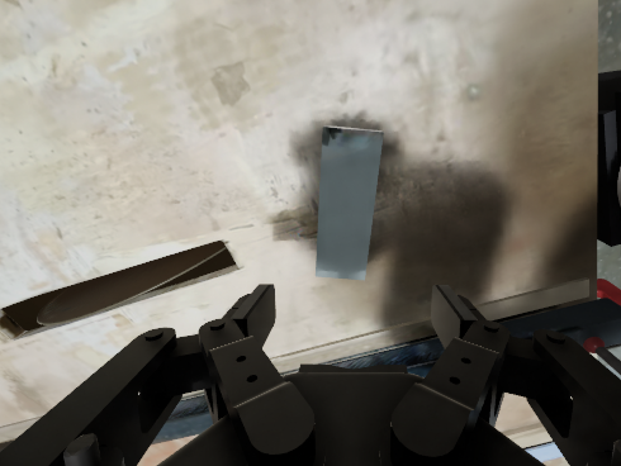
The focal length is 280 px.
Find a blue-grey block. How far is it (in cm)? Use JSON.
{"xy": [361, 156], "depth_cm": 24.0}
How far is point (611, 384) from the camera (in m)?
0.072
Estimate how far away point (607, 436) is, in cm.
6.4
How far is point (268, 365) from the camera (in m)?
0.072
